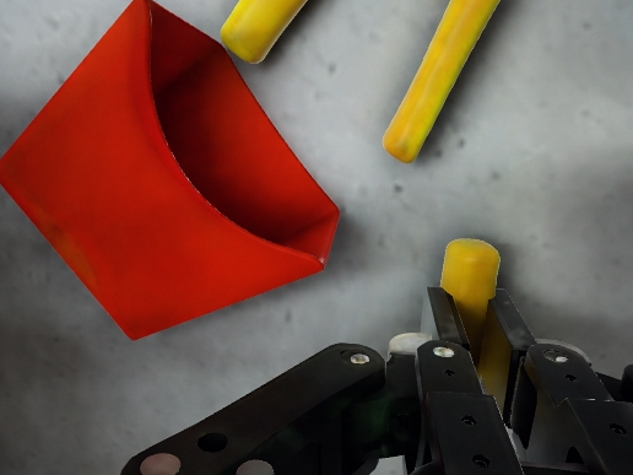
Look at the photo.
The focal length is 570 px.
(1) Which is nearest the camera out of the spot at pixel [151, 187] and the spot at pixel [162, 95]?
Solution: The spot at pixel [151, 187]
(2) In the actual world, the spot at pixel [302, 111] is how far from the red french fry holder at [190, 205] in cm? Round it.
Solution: About 4 centimetres
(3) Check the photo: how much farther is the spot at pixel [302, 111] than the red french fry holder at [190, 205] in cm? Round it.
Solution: About 2 centimetres
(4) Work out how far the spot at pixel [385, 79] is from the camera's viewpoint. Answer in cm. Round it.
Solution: About 15 centimetres
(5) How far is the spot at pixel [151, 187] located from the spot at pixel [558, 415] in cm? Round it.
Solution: About 10 centimetres
